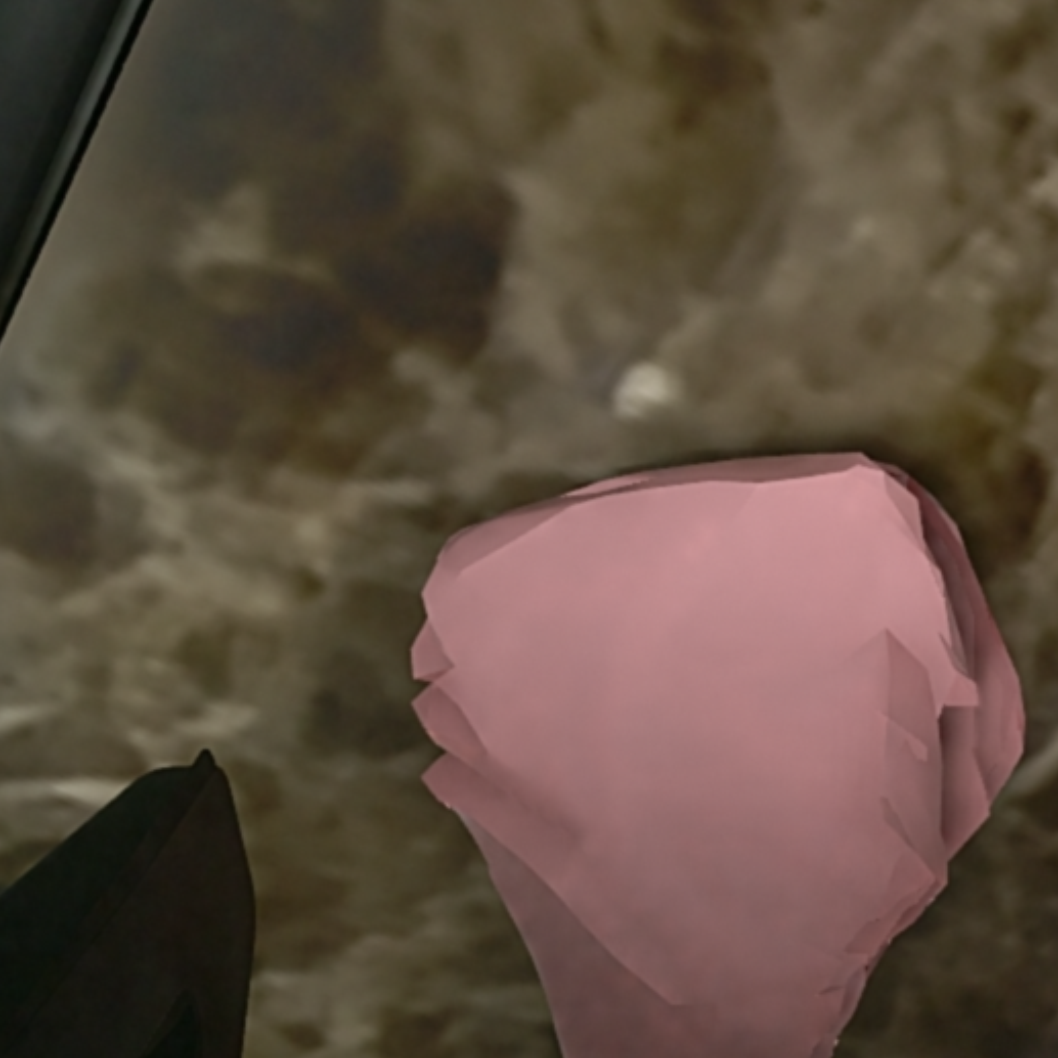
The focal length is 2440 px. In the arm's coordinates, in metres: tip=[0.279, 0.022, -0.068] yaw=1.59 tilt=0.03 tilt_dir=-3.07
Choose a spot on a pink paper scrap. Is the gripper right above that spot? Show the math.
Pink paper scrap: at (696, 631)
Spot straight below the gripper: (690, 810)
Offset right in the picture ≈ 0.000 m
Offset up in the picture ≈ 0.011 m
Picture right, in the arm's axes = (cos(yaw), sin(yaw)) = (cos(1.59), sin(1.59)) = (-0.019, 1.000)
Picture up, in the arm's axes = (-sin(yaw), cos(yaw)) = (-1.000, -0.019)
Move = offset right × picture right + offset up × picture up = 0.000 × (-0.019, 1.000) + 0.011 × (-1.000, -0.019) = (-0.011, 0.000) m
Goal = tip + move = (0.279, 0.022) + (-0.011, 0.000) = (0.268, 0.022) m
Length of the move = √((-0.011)² + 0.000²) = 0.011 m
Lined up (within 0.02 m)? 0.011 < 0.02, so yes
